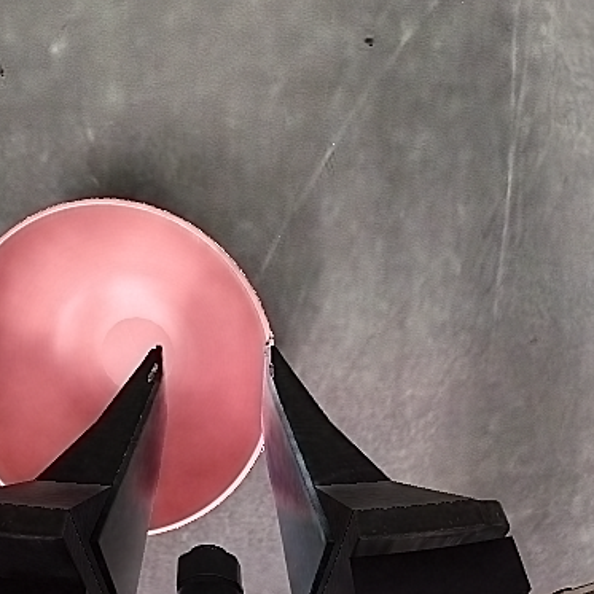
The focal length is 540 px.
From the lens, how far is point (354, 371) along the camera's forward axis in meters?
0.289

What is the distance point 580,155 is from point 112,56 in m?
0.284

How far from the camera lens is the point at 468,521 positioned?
7.8cm

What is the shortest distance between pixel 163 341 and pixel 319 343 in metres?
0.082

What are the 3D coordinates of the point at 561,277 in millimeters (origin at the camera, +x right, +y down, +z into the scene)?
(155, -9, 293)

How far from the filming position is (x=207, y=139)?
0.282 meters

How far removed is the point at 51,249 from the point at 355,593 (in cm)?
21.9

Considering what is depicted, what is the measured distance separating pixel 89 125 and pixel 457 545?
0.279m

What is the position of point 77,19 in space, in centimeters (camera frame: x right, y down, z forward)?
(-12.8, -16.6, 27.6)

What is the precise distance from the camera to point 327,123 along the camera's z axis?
28.5cm

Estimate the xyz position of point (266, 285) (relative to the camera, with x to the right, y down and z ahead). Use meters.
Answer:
(-0.016, -0.006, 0.285)

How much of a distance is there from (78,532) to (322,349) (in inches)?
8.53

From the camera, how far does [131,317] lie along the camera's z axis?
0.277m

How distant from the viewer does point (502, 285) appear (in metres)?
0.292

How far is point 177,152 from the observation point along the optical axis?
11.06 inches

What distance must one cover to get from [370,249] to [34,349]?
0.185 metres

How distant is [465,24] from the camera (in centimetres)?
28.7

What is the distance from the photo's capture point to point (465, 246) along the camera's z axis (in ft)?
0.951
